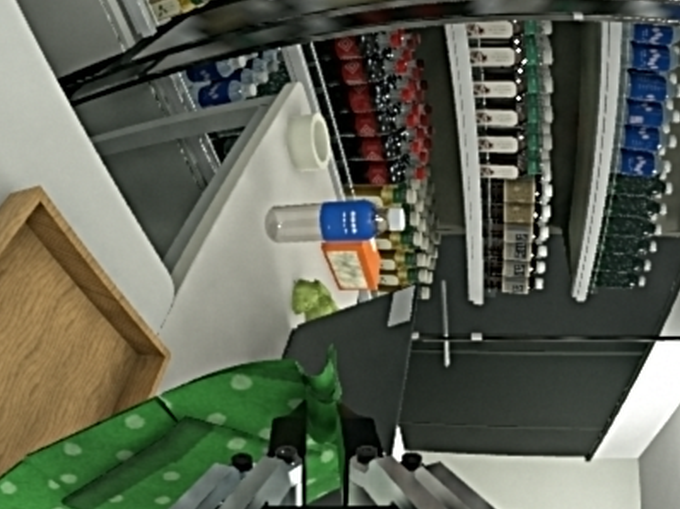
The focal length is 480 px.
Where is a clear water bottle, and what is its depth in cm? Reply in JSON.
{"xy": [296, 219], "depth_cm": 70.6}
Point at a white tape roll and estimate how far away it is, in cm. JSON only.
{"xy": [299, 134], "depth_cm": 79.5}
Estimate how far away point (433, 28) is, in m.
1.101
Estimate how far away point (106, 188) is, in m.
0.412
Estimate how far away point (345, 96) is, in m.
0.992
